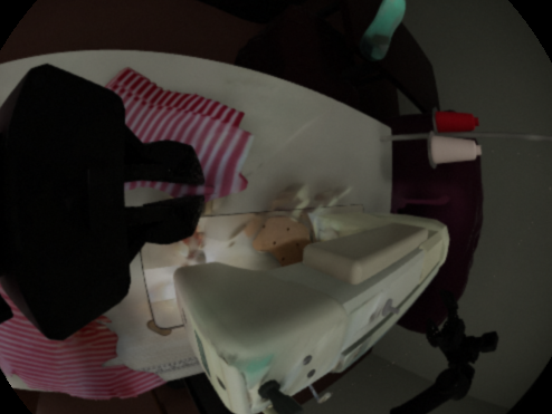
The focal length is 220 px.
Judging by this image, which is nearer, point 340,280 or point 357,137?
point 340,280

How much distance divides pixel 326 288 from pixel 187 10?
57.03 inches

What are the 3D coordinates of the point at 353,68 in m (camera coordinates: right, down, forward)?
(0.327, -0.581, 0.744)

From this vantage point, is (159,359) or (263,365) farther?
(159,359)

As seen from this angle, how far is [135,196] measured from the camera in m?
0.245

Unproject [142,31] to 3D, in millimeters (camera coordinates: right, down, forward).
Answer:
(-674, -898, 700)

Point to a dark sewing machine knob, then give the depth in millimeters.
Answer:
(279, 398), 96 millimeters

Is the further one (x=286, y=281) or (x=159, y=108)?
(x=159, y=108)

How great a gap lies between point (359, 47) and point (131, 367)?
3.170 feet

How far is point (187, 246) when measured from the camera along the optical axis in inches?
11.58

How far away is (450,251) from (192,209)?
1.051m

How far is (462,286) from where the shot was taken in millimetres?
755

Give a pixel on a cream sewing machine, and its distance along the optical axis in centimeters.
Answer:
(292, 327), 12.4 centimeters

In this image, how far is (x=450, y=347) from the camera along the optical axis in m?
0.341

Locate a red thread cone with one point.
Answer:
(467, 118)

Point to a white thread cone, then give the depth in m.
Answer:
(451, 152), 0.364 m

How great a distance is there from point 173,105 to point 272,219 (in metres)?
0.238

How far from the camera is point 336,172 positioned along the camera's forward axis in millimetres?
469

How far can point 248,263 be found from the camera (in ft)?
1.177

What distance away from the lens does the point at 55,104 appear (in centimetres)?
3.3

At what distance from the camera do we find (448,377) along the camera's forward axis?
306 mm
